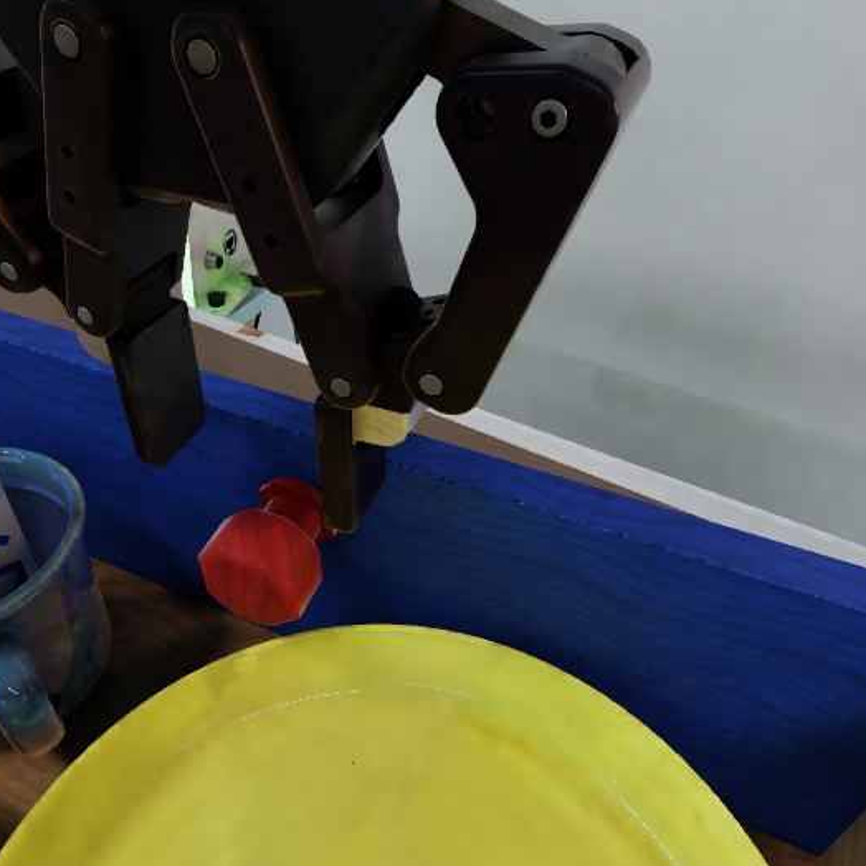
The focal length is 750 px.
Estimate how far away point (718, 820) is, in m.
0.181
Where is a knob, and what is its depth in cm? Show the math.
Position in the image: (263, 567)
Edges: (228, 517), (318, 583)
Size in the image = √((318 - 228)² + (583 - 517)²) = 112 px
Physical size ≈ 3.1 cm
Distance = focal length · physical size / size in the image = 750 · 3.1 / 112 = 20.8 cm
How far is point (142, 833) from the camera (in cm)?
19.1
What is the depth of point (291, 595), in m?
0.197
